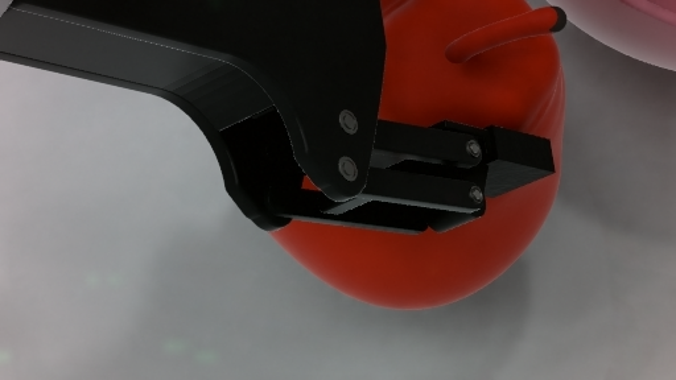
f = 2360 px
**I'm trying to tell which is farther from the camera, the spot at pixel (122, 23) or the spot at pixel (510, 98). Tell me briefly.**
The farther one is the spot at pixel (510, 98).

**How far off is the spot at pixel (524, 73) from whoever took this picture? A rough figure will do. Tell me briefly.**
That's 51 cm.

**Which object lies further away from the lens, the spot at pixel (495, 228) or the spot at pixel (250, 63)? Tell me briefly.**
Probably the spot at pixel (495, 228).

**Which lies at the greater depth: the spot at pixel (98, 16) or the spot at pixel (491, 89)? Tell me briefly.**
The spot at pixel (491, 89).

